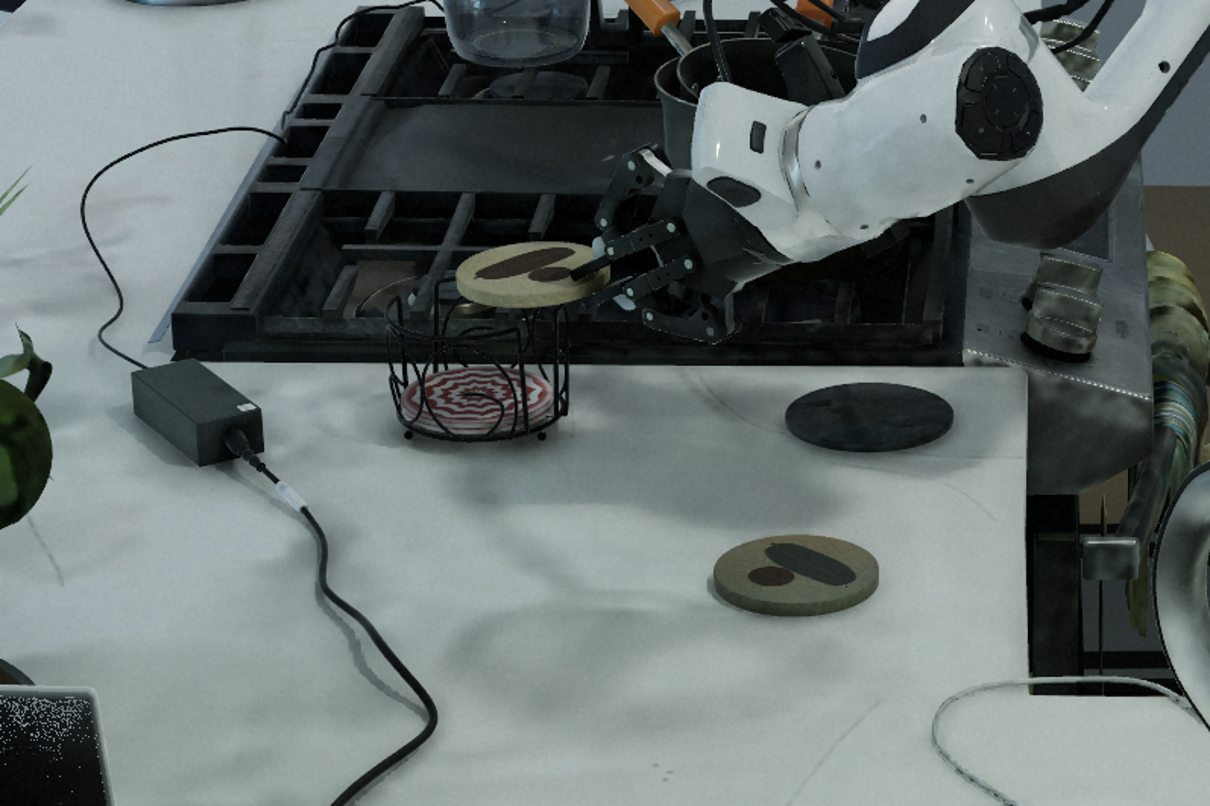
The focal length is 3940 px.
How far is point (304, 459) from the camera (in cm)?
255.7
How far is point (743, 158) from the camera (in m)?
2.336
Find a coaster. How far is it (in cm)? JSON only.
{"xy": [761, 568], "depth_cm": 235.9}
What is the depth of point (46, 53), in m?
3.419
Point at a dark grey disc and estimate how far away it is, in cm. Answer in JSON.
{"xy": [832, 418], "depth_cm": 258.8}
